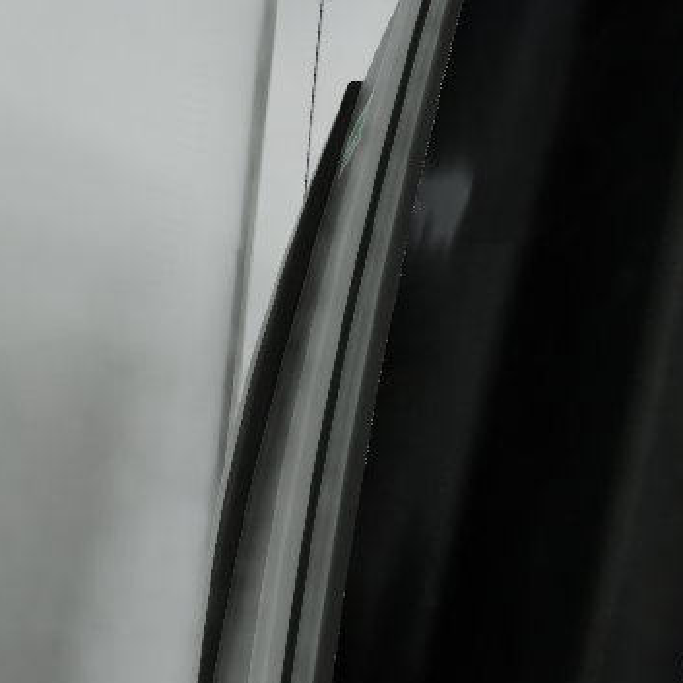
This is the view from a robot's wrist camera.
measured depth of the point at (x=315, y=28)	76 cm
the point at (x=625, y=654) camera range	11 cm
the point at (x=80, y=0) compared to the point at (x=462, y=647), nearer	The point at (x=462, y=647)
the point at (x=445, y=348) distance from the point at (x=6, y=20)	58 cm
